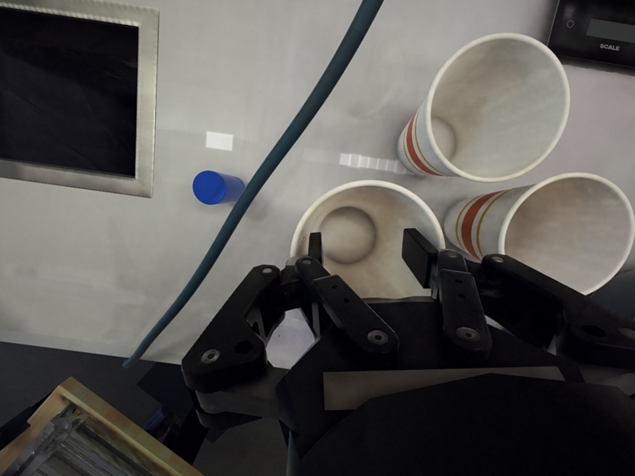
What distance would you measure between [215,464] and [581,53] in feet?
6.565

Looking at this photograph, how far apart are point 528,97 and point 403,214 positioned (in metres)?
0.123

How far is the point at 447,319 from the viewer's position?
78 mm

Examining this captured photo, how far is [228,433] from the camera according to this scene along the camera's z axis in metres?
1.375

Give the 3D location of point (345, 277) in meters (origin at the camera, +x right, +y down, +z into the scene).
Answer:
(0.024, 0.034, 0.225)

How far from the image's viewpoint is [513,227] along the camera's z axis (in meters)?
0.265

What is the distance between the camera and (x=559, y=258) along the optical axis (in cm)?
21.2

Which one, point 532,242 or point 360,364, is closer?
point 360,364

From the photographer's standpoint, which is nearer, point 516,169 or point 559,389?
point 559,389

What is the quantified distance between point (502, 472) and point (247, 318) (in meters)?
0.077

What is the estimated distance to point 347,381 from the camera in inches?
2.52

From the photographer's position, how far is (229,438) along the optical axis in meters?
1.380

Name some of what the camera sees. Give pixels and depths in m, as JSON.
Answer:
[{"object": "blue cylinder", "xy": [223, 192], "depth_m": 0.224}, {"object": "dark teal cable", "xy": [324, 90], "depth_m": 0.135}, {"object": "paper cup", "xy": [473, 135], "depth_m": 0.241}]

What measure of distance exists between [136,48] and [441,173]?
0.371m

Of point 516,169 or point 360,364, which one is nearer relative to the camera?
point 360,364

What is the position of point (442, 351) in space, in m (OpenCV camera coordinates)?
(0.036, 0.033, 0.075)

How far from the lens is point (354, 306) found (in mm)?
85

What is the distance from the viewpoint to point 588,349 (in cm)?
7.4
